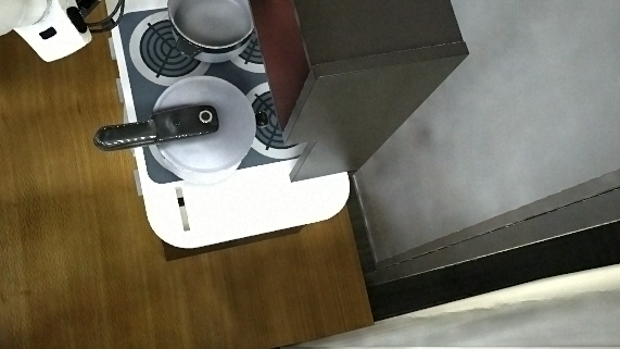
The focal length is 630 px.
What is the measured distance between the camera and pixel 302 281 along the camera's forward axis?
1.363 metres

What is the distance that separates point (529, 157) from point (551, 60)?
0.145 meters

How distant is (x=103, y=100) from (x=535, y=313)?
3.492 ft

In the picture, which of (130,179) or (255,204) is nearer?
(255,204)

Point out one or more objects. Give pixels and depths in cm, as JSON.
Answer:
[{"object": "grey pot", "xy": [197, 128], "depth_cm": 76.2}]

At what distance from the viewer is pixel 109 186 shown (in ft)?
4.391

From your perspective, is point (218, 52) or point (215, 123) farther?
point (218, 52)

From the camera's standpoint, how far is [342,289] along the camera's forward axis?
137.5cm

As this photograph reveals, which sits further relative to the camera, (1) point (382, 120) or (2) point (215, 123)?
(2) point (215, 123)

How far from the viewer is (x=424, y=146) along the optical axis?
1198mm

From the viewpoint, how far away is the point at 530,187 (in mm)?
887

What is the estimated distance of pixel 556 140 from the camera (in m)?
0.812

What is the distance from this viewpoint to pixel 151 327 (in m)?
1.279

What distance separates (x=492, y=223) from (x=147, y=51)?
1.934 feet

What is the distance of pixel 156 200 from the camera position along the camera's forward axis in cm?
83.4

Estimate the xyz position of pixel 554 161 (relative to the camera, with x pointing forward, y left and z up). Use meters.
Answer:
(0.824, -0.319, 0.017)

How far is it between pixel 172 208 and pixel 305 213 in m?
0.182

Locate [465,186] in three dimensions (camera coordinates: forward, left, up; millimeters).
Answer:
(1070, -264, -20)
